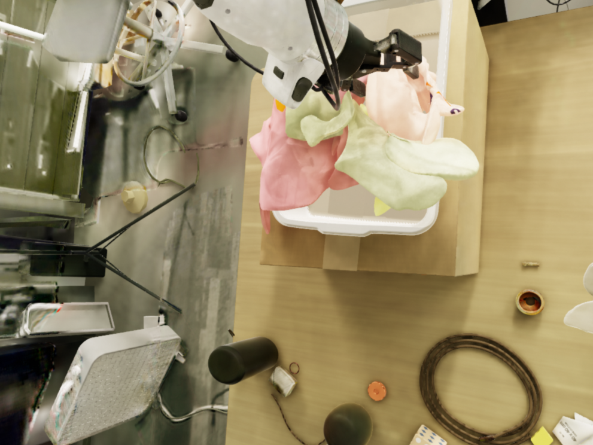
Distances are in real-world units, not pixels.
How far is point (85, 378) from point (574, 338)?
173.2cm

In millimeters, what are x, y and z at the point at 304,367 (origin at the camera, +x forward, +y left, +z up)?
(1049, -19, -355)

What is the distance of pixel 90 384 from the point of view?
5.937ft

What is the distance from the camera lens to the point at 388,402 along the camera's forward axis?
94.1cm

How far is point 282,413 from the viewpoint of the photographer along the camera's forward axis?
106.4cm

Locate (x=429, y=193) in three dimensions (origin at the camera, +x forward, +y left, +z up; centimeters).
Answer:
(55.9, -17.4, 3.8)

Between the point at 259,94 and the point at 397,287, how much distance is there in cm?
64.4

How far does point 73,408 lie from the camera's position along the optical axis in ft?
5.894

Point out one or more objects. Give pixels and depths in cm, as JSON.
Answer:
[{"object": "brown cable coil", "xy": [518, 428], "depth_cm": 81.1}, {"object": "small yellow block", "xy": [543, 436], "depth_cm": 78.6}, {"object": "light green cloth", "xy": [369, 157], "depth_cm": 60.5}, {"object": "dark round speaker", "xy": [344, 433], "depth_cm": 88.0}, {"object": "light grey slab", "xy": [110, 394], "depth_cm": 195.1}, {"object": "stool", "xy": [75, 35], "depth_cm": 191.7}]

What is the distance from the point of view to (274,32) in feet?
1.432

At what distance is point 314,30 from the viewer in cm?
37.2

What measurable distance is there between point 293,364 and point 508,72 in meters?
0.815

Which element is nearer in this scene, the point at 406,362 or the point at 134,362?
the point at 406,362

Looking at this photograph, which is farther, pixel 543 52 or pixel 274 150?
pixel 543 52

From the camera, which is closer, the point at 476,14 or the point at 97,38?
the point at 476,14

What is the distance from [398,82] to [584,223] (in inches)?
18.28

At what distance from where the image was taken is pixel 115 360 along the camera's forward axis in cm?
185.8

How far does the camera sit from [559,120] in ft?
2.718
